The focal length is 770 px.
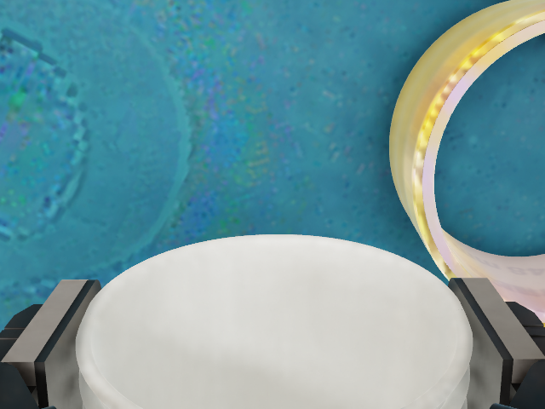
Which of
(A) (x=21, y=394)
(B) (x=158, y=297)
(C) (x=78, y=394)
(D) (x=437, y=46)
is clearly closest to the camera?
(A) (x=21, y=394)

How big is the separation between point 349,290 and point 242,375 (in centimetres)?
3.4

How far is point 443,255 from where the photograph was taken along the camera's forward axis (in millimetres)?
210

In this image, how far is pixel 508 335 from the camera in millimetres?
124

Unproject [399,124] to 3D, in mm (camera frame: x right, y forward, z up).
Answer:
(38, 231, 24)

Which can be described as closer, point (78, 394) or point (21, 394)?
point (21, 394)

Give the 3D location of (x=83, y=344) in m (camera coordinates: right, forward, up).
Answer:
(-0.032, 0.131, -0.024)

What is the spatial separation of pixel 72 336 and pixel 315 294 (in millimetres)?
60

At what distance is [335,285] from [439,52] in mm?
88

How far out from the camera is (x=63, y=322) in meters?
0.130

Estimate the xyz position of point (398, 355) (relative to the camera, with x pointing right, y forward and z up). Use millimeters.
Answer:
(27, 163, -32)

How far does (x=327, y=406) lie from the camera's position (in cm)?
18.1

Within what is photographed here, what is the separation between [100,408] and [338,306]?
64 millimetres

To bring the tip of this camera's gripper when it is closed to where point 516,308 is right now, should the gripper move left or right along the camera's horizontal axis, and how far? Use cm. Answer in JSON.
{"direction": "right", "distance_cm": 4.5}

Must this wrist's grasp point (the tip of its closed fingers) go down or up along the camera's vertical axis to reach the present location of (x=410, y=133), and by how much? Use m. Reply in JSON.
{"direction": "up", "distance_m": 0.043}

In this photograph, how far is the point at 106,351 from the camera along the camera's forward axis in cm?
14.6

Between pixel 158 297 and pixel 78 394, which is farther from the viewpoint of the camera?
pixel 158 297

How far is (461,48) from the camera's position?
207 mm

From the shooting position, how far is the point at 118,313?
0.152 m

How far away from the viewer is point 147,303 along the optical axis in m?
0.160

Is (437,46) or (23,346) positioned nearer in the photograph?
(23,346)

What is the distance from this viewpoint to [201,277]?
16.9 centimetres

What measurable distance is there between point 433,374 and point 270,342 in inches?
1.67

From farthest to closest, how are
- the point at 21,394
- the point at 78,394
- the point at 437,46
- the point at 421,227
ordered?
1. the point at 437,46
2. the point at 421,227
3. the point at 78,394
4. the point at 21,394

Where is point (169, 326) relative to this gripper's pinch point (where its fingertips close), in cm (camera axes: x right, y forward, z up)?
(-2.3, 1.1, -0.3)

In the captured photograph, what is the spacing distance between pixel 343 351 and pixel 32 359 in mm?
78

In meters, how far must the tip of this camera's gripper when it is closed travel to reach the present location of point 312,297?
0.021
